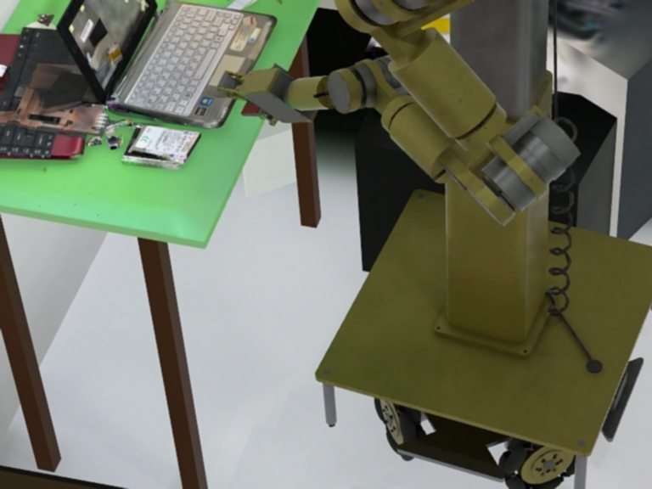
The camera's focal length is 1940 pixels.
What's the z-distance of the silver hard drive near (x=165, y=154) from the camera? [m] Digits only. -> 3.09
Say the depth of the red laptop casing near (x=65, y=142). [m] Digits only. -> 3.11
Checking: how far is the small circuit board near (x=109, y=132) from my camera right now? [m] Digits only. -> 3.14
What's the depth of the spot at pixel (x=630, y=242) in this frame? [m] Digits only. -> 3.55
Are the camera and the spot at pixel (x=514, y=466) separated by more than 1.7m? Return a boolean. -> true
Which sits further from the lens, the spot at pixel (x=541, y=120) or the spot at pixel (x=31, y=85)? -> spot at pixel (x=31, y=85)
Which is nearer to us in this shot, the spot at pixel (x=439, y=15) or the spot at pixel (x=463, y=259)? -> spot at pixel (x=439, y=15)
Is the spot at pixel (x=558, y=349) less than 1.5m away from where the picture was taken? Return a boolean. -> false
